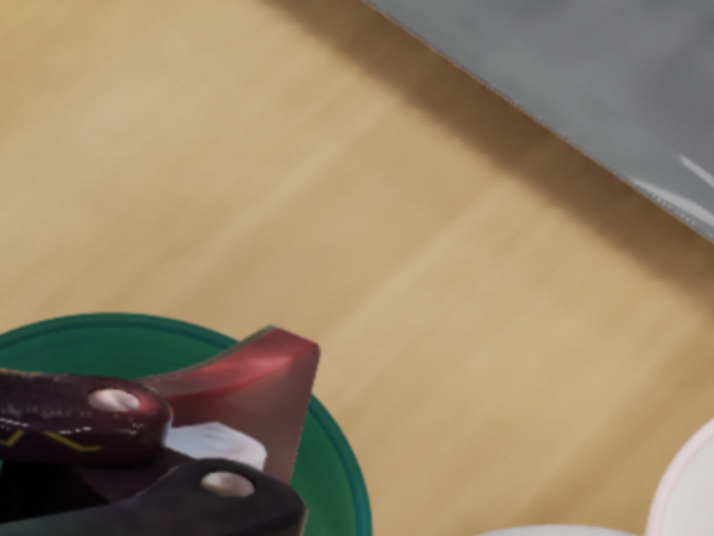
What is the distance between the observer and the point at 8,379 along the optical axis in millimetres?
247

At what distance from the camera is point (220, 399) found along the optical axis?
26.8 centimetres

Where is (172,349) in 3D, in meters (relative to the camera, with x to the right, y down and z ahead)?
(-0.029, 0.013, 0.397)

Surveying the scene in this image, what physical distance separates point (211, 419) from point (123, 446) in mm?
24

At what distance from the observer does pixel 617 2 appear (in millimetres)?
536

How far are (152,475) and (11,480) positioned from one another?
0.57 inches

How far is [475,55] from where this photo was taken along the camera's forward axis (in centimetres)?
52.3

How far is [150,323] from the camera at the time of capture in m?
0.39

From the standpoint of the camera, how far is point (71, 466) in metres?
0.24

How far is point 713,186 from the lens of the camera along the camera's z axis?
1.665 feet

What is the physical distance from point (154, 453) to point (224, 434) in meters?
0.02

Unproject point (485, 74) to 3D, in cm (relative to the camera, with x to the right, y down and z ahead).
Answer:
(2.6, -4.0, 52.0)

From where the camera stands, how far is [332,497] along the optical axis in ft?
1.27

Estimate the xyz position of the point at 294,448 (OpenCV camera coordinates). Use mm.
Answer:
(-7, 21, 290)

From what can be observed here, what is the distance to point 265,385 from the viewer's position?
276mm
